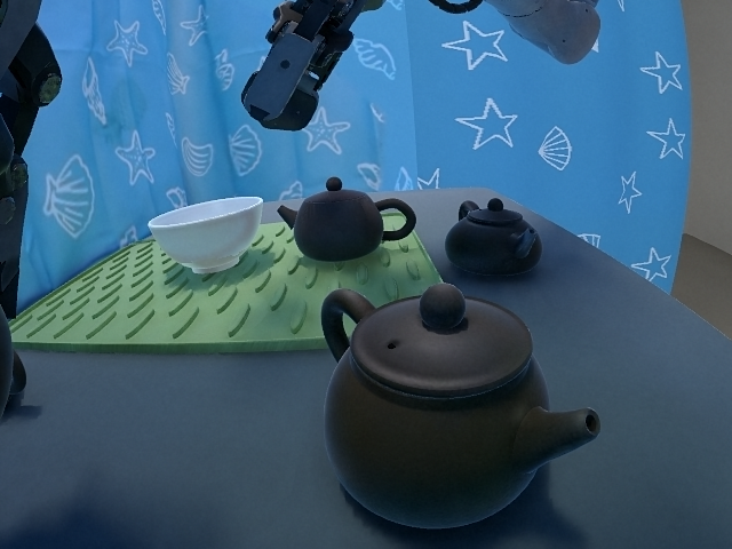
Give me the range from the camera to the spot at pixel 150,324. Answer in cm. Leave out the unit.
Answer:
23.2
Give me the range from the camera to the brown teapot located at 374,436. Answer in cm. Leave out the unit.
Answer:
8.6
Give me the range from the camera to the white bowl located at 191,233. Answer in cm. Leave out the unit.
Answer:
27.1
